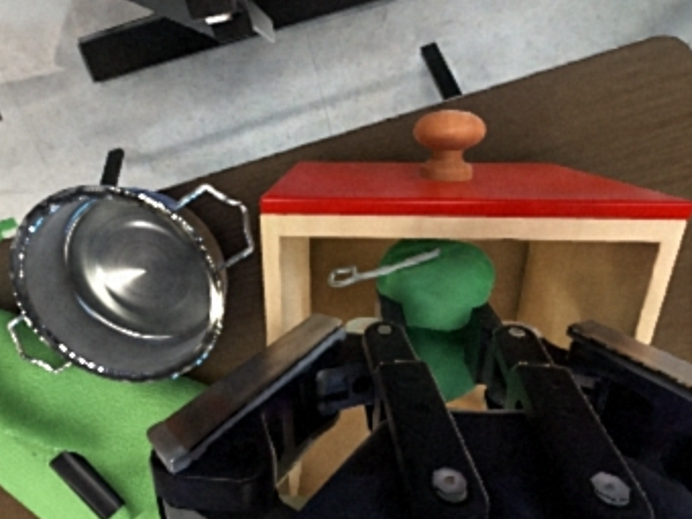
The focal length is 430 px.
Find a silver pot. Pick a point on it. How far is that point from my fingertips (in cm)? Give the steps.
Where the fingertips would meet: at (426, 304), depth ≈ 16.9 cm
Silver pot: at (153, 257), depth ≈ 22.3 cm
Forward = object depth − fingertip depth = 22.3 − 16.9 = 5.4 cm
Right of the fingertips ≈ -12.8 cm
Down from the fingertips ≈ -2.0 cm
Straight-line distance = √(forward² + right² + down²) = √(5.4² + (-12.8)² + (-2.0)²) = 14.0 cm
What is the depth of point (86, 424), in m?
0.253
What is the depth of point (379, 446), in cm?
8.5
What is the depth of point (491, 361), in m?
0.127
